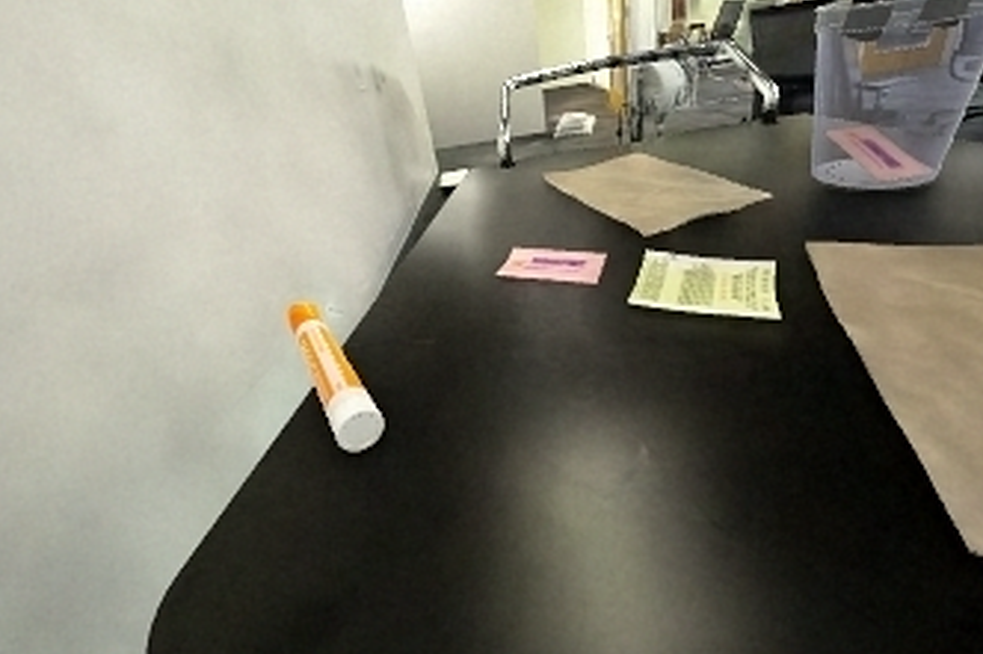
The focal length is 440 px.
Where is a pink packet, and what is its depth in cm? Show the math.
Position in the image: (587, 261)
Edges: (506, 261), (600, 268)
Size in the image = √((600 - 506)² + (268 - 261)²) = 94 px
Actual size ≈ 6.0 cm
Depth = focal length · actual size / size in the image = 440 · 6.0 / 94 = 28.1 cm
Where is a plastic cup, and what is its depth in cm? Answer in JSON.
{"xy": [883, 78], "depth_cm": 25.5}
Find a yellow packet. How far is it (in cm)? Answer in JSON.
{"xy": [700, 279], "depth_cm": 22.8}
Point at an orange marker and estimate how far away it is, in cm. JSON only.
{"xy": [344, 406], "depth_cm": 16.9}
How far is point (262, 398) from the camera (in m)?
1.188
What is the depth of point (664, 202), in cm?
33.1
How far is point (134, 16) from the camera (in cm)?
92.8
